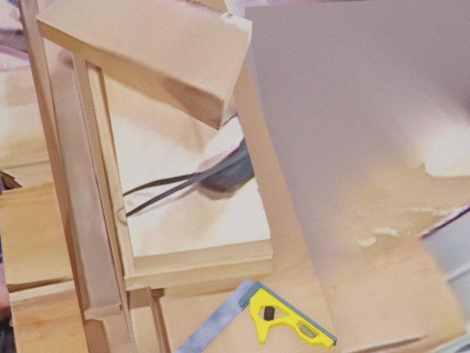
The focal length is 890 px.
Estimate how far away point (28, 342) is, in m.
1.176
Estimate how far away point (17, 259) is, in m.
1.253
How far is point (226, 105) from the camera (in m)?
1.191
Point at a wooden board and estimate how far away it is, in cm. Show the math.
Pixel: (117, 25)
Edge pixels: (44, 7), (238, 77)
Size in pixels = √((238 − 44)² + (77 − 7)²) = 206 px
Physical size ≈ 29.6 cm
Depth = focal length × physical size ÷ size in pixels = 890 × 29.6 ÷ 206 = 127.9 cm
